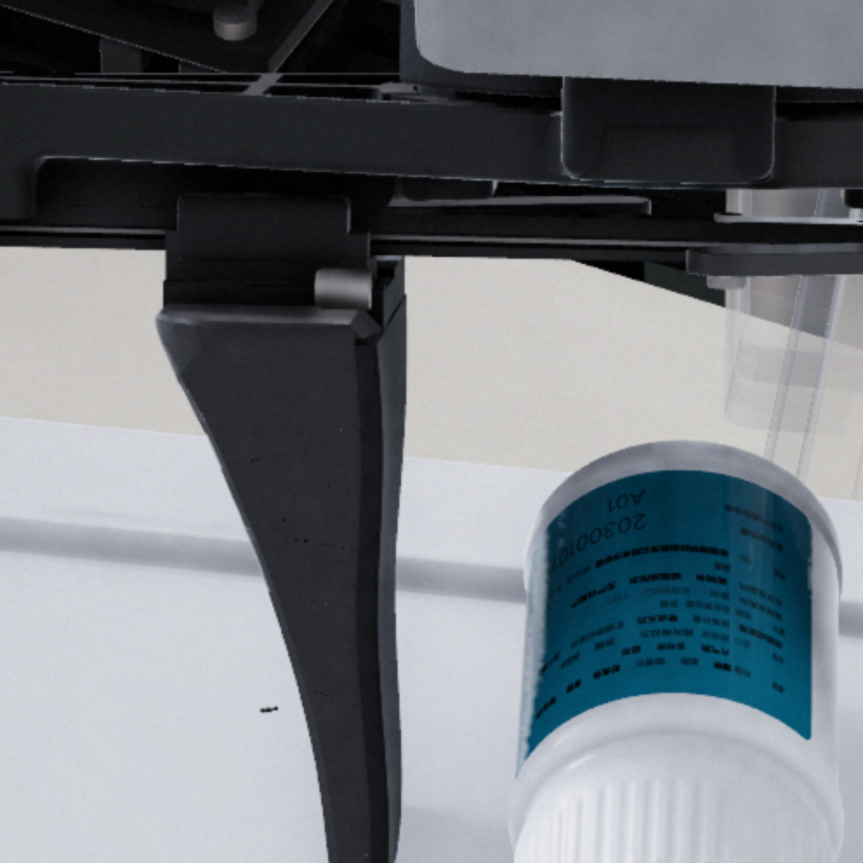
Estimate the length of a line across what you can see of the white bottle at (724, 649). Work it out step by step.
Actual span ≈ 3.6 cm
Edge pixels: (524, 644), (838, 653)
Span in pixels = √((838 - 524)² + (653 - 644)²) = 314 px
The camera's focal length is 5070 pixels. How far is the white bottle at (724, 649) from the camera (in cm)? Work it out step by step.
Depth = focal length · actual span / span in pixels = 5070 · 3.6 / 314 = 58.1 cm
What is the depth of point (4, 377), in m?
1.023
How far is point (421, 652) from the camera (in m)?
0.618
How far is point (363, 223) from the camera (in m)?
0.571
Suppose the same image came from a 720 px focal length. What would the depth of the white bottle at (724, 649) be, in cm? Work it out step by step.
Depth = focal length · actual span / span in pixels = 720 · 3.6 / 314 = 8.3 cm
